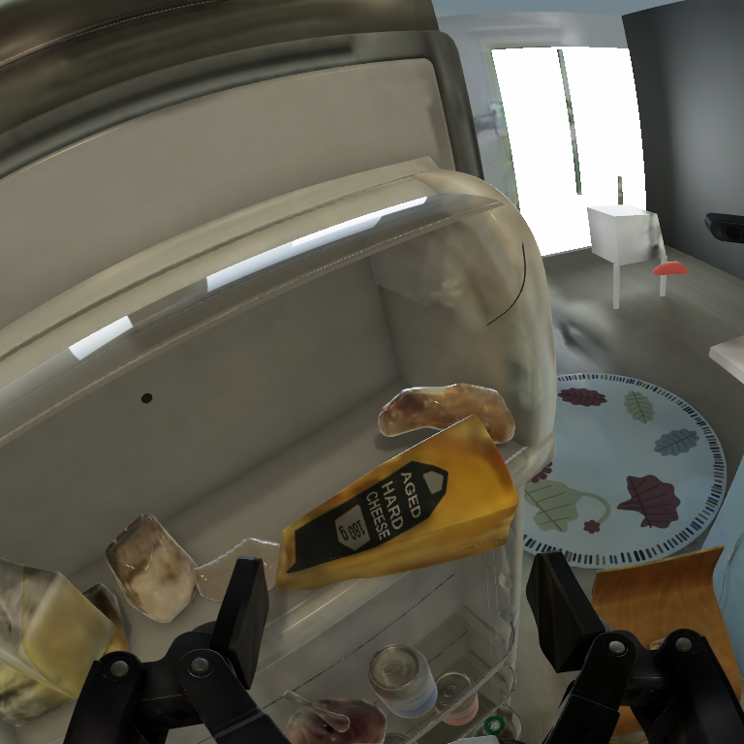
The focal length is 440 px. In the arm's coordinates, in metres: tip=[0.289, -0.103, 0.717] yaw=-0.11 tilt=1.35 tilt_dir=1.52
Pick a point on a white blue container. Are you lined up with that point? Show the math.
White blue container: pixel (399, 683)
Spot straight below the gripper: below the image
Offset right in the image ≈ -0.056 m
Offset up in the image ≈ 0.064 m
Image right, in the arm's axes = (cos(yaw), sin(yaw)) = (cos(-0.11), sin(-0.11)) = (0.994, -0.110)
Image up, in the arm's axes = (-sin(yaw), cos(yaw)) = (0.110, 0.994)
Move = offset right · image right + offset up · image up = -0.056 · (0.994, -0.110) + 0.064 · (0.110, 0.994) = (-0.049, 0.070) m
New position = tip + move = (0.289, -0.103) + (-0.049, 0.070) = (0.240, -0.033) m
Distance to move = √((-0.049)² + 0.070²) = 0.085 m
Lined up (within 0.02 m)? 0.085 ≥ 0.02, so no
